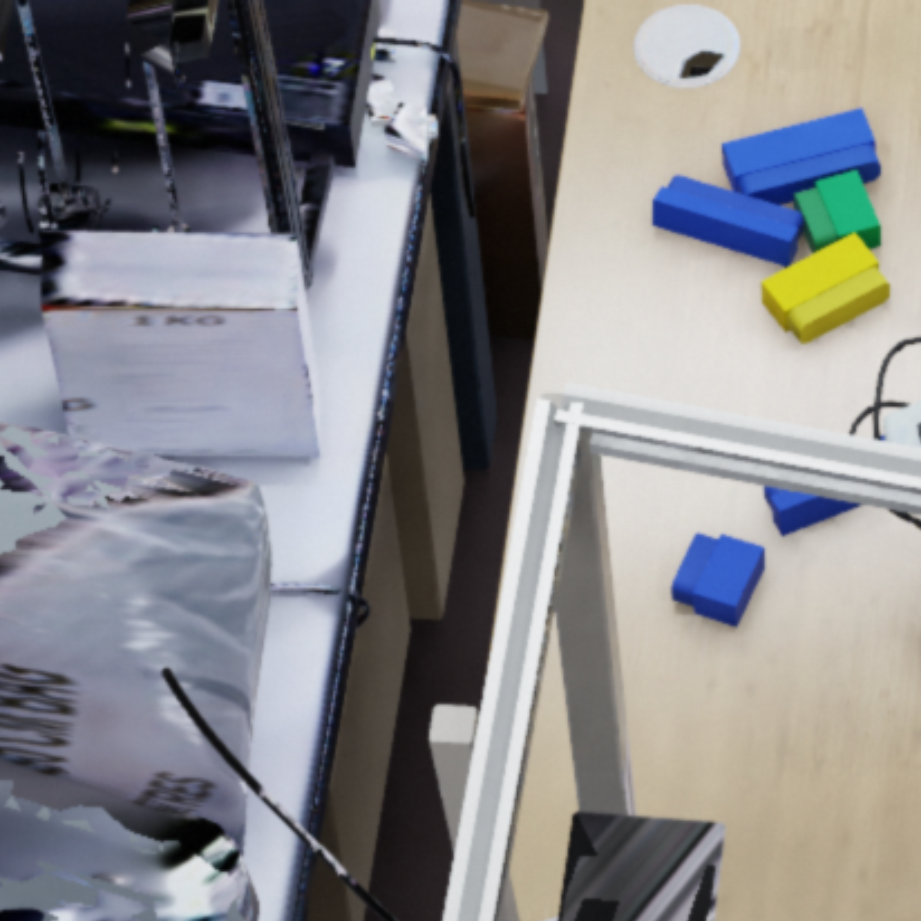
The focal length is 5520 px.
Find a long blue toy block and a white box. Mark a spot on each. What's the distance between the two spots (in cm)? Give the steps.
Long blue toy block: pixel (747, 159), depth ≈ 475.2 cm
White box: pixel (229, 387), depth ≈ 450.8 cm
Gap in the image plane ≈ 47.4 cm
Depth gap = 475.2 − 450.8 = 24.4 cm
Total distance = √(gap in the image plane² + depth gap²) = √(47.4² + 24.4²) = 53.3 cm
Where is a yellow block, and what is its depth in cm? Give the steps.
Pixel: (837, 296)
Opposite edges: (773, 317), (878, 263)
Size in the image = √((878 − 773)² + (317 − 263)²) = 118 px
Physical size ≈ 10.0 cm
Depth = focal length × physical size / size in the image = 5520 × 10.0 / 118 = 467.8 cm
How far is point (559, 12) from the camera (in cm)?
590.3
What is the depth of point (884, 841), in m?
4.401
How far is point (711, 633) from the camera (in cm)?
451.8
